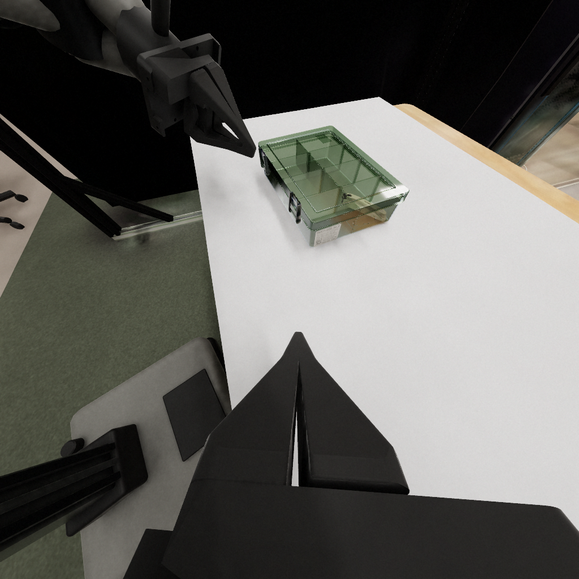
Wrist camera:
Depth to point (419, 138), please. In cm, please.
37.2 cm or so.
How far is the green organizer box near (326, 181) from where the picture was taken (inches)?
9.1 in or so.
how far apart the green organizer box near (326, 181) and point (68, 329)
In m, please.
Roughly 1.410 m.
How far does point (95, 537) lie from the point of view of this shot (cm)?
About 45.5 cm from the camera.
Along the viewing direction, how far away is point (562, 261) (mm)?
222 mm, roughly.
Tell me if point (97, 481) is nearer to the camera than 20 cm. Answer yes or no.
No
